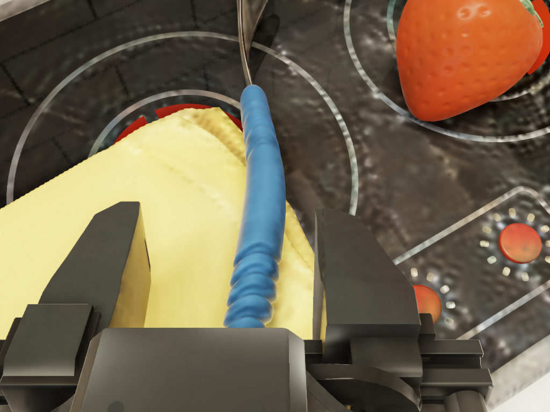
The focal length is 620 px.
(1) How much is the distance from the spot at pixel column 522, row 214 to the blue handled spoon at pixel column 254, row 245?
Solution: roughly 8.6cm
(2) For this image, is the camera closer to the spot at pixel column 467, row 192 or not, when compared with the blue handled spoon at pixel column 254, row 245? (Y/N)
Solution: N
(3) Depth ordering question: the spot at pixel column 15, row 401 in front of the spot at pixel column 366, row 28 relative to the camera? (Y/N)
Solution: Y
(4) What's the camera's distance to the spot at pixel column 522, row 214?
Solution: roughly 18.5cm
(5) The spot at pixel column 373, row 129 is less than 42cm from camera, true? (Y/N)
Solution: Y
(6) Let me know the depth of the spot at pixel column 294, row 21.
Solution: roughly 21.1cm
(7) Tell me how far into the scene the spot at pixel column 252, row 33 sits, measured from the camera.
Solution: roughly 20.6cm
